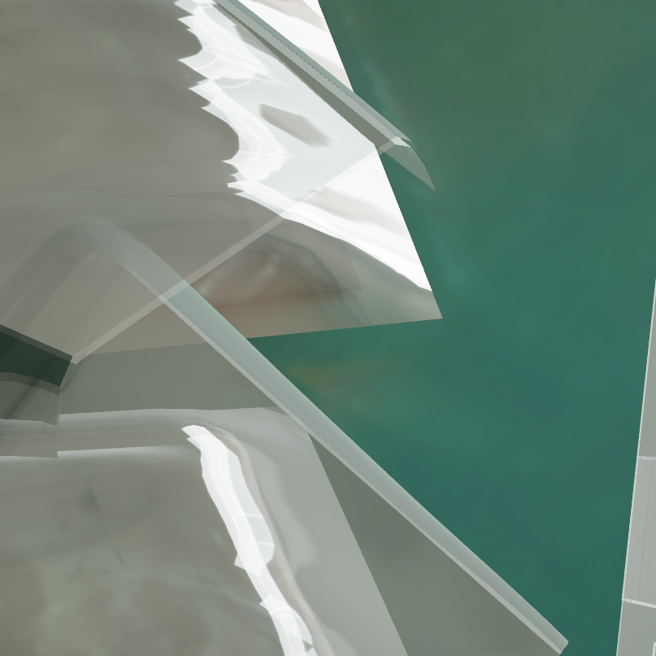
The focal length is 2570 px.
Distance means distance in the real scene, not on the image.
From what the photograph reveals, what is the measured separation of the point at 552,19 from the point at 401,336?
163 millimetres

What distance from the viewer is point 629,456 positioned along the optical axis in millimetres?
1097

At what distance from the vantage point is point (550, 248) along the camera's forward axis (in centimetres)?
112.2

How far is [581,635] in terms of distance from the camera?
3.529 feet

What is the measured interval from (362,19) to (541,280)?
145 mm

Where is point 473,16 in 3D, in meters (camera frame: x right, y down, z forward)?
(0.065, -0.140, 1.152)

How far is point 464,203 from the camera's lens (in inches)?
44.40

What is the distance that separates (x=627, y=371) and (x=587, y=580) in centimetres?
9.3

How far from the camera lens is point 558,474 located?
1.094 meters

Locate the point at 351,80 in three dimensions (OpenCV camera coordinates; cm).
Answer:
(1.1, -11.0, 114.4)

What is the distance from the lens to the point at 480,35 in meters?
1.150

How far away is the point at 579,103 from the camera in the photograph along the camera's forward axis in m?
1.141

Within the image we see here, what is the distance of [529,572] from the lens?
108.3cm

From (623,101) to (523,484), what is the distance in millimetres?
180

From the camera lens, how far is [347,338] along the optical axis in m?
1.111

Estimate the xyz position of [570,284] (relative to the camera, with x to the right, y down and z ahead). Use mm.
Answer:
(105, -19, 1118)

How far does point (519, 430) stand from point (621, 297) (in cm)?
7.5

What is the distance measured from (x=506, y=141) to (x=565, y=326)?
0.088 meters
